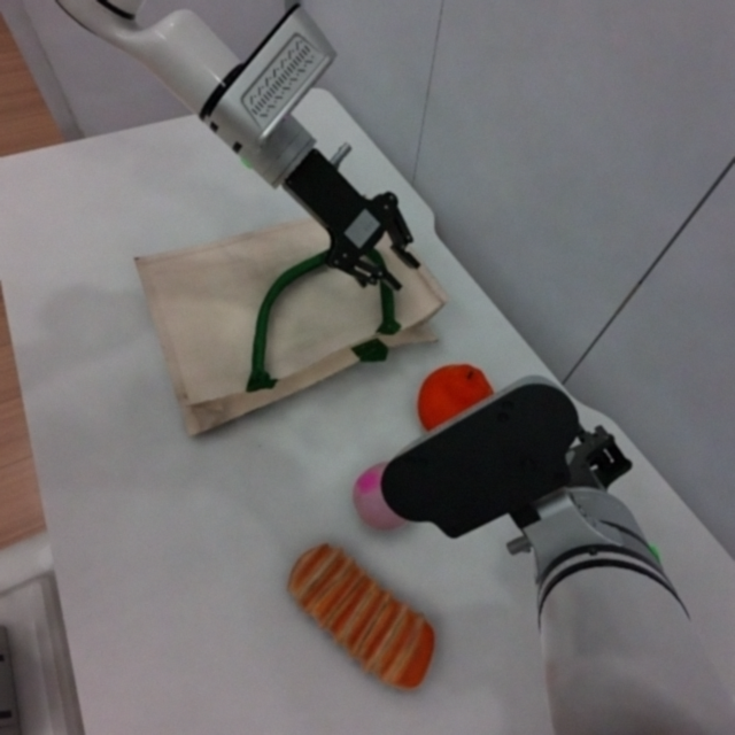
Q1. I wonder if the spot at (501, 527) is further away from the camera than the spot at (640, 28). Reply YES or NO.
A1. YES.

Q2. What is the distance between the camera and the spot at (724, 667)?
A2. 0.442m.

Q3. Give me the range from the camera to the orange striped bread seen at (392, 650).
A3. 0.402m.

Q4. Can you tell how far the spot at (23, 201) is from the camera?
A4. 0.720m.

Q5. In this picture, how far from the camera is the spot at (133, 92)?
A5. 0.860m.

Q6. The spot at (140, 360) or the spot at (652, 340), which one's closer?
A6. The spot at (652, 340).

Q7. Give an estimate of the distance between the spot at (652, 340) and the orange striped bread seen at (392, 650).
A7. 0.380m.

